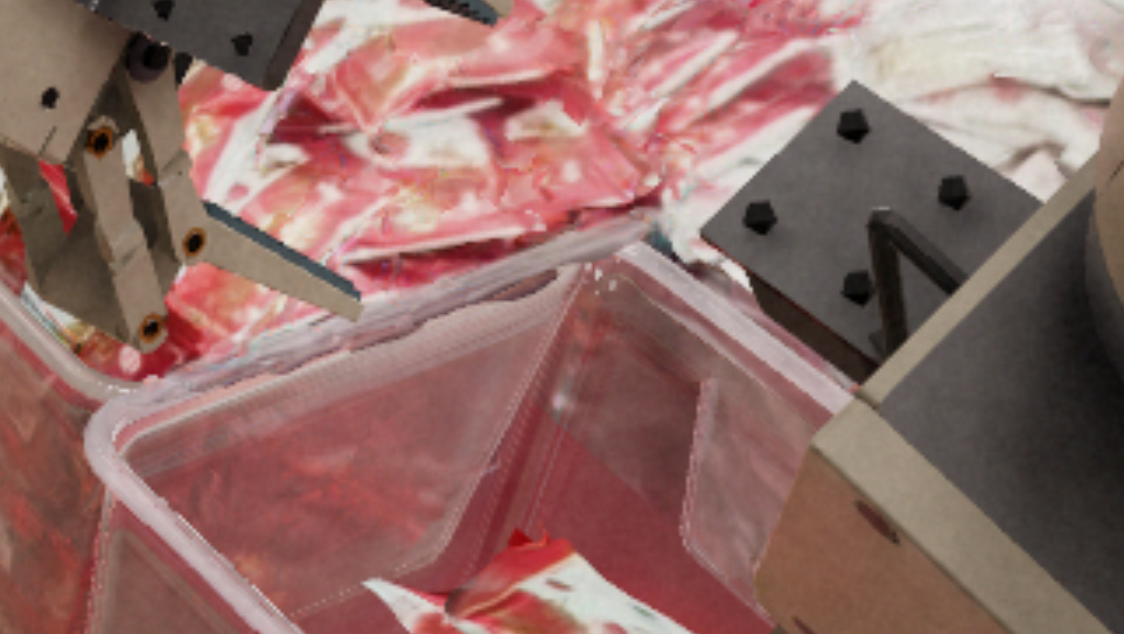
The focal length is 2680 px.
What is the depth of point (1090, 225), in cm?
23.2
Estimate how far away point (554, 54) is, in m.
0.690
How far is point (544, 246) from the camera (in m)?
0.702
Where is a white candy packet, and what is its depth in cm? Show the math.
Position in the image: (971, 12)
Edges: (855, 41), (1067, 14)
Apparent span = √((1067 - 855)² + (41 - 14)²) = 214 px
Physical span ≈ 5.8 cm
Distance from the camera = focal length × physical span / apparent span = 2680 × 5.8 / 214 = 72.6 cm
